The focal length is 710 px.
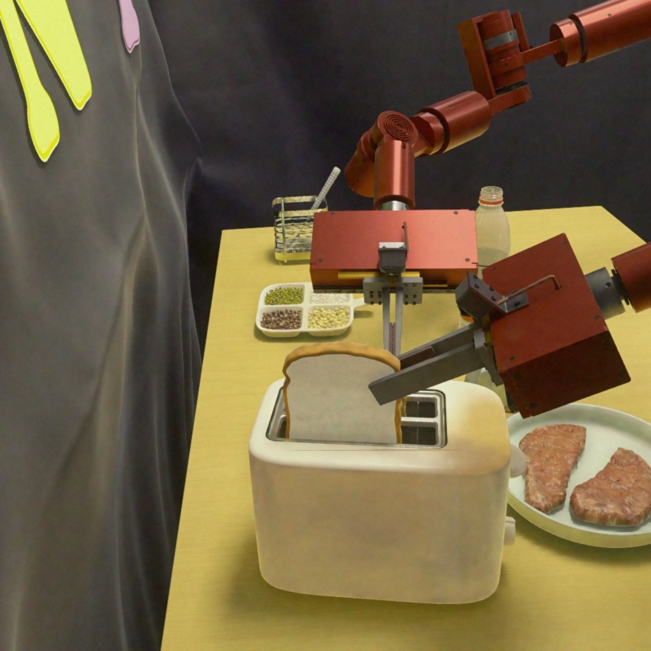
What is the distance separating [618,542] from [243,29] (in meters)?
1.512

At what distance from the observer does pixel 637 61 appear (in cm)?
182.7

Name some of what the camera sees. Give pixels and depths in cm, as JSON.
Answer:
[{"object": "white divided tray", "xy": [304, 321], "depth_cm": 106.8}, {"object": "white toaster", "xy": [411, 550], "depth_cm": 59.6}, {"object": "brown steak", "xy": [545, 466], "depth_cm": 76.5}, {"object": "metal wire basket", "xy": [303, 251], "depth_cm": 131.1}]

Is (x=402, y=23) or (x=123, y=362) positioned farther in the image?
(x=402, y=23)

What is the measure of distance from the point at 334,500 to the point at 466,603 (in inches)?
6.29

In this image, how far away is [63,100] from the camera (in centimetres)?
80.9

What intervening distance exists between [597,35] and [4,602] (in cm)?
93.5

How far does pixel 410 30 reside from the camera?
177.1 cm

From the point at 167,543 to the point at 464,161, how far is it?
1210 millimetres

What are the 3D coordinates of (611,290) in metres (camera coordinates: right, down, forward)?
(0.200, -0.024, 0.500)

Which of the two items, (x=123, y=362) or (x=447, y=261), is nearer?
(x=447, y=261)

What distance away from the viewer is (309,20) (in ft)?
5.714

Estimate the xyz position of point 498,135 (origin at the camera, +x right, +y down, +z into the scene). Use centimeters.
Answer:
(45.4, -49.7, 187.3)

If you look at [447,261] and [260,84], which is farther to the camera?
[260,84]

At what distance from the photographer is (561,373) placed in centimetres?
46.2

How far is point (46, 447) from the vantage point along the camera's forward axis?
1.702 ft

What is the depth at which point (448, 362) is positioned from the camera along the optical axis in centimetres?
54.3

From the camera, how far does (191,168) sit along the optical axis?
1745mm
